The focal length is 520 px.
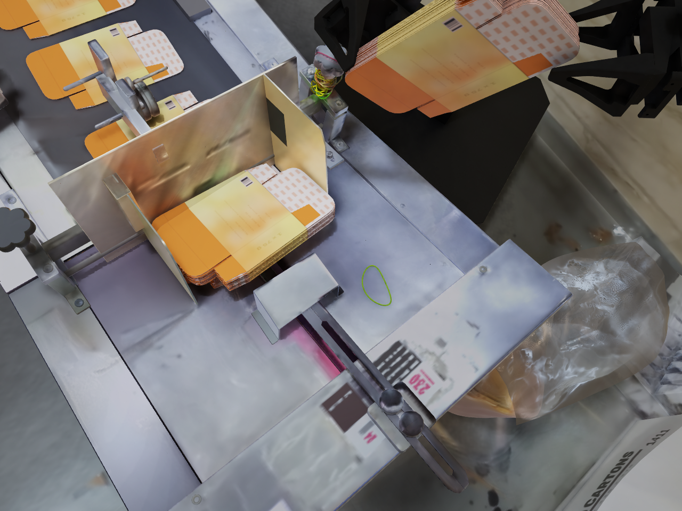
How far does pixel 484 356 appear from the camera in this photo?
0.61 metres

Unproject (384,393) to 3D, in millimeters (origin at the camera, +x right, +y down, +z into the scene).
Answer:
(47, 147, 552)

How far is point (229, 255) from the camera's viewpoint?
0.61 meters

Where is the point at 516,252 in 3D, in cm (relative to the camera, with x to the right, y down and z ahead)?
(23.1, -0.4, 68.0)

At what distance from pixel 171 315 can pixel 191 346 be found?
5.0cm

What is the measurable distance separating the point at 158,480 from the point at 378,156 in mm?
518

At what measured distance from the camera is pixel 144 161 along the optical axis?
591 millimetres

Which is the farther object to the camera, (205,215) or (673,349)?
(673,349)

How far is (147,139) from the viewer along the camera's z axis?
1.876ft

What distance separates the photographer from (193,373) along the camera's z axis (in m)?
0.61

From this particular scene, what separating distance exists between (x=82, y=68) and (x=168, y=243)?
0.35m

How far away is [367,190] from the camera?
74.7 centimetres

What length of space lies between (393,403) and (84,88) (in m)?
0.62

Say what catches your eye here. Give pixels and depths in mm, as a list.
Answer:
- gray guide rollers (139, 102): 627 mm
- slotted metal guide bar (397, 403): 546 mm
- gray scalloped knob (326, 57): 657 mm

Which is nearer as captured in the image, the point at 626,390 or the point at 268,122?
the point at 268,122

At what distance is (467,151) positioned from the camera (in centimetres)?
144.8

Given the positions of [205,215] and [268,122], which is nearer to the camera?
[205,215]

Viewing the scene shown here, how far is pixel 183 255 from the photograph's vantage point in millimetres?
612
